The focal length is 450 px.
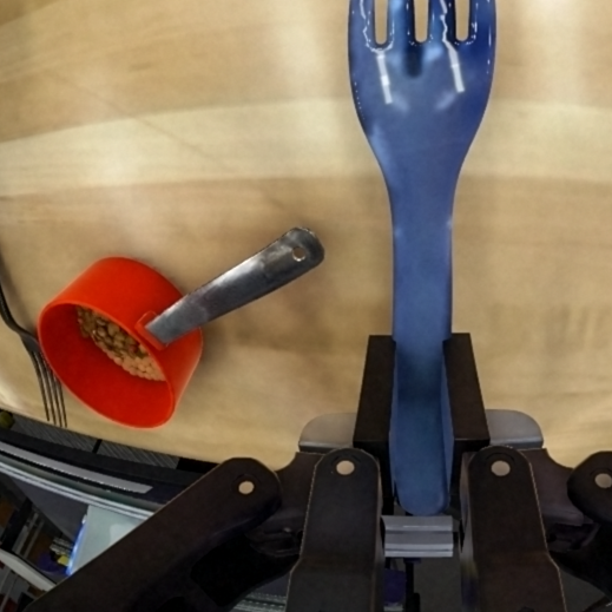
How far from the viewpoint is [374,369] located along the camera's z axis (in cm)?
10.2

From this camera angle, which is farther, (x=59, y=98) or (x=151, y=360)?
(x=151, y=360)

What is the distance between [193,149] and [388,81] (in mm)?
104

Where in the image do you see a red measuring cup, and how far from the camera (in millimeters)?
[89, 377], 212 millimeters

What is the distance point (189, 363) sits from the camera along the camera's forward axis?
0.194 meters

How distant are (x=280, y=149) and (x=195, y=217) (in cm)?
4.6

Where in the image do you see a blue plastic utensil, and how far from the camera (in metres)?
[435, 133], 0.074 metres

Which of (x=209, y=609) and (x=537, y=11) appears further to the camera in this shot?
(x=537, y=11)

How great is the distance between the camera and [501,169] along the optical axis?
13.3cm

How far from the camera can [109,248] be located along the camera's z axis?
0.193m

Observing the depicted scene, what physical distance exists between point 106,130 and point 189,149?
39 mm

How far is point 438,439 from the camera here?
126 millimetres

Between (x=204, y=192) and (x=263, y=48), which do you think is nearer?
(x=263, y=48)

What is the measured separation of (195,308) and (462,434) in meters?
0.100

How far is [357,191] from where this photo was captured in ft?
0.494

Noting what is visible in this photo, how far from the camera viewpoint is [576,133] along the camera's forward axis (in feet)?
0.390

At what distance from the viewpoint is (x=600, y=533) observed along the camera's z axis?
7.2 cm

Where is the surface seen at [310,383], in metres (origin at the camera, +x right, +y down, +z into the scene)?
(0.002, 0.037, 0.211)

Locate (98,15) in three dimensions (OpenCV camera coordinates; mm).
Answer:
(-86, -102, 133)
